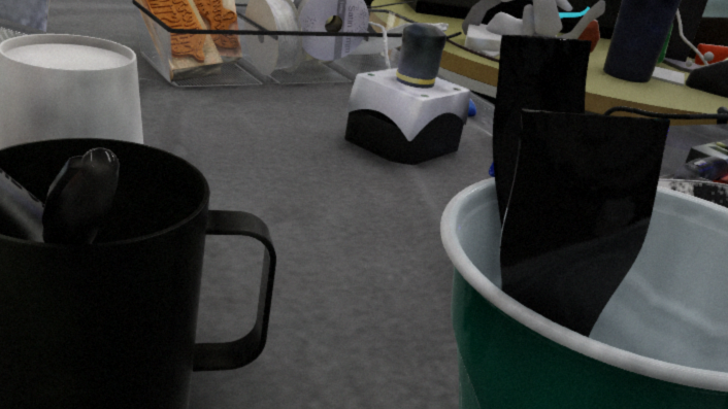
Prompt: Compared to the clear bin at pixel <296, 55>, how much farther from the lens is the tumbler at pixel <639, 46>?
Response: 14.8 inches

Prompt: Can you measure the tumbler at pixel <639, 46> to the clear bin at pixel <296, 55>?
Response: 25.1 inches

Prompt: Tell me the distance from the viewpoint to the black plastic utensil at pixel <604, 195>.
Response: 4.8 inches

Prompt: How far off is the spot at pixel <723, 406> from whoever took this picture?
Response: 5.2 inches

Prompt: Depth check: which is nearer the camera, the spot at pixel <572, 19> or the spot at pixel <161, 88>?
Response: The spot at pixel <161, 88>

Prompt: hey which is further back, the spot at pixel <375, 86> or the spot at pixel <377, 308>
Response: The spot at pixel <375, 86>

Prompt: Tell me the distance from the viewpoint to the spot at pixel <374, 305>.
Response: 15.0 inches

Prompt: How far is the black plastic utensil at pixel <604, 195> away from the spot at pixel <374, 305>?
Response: 10.5 inches

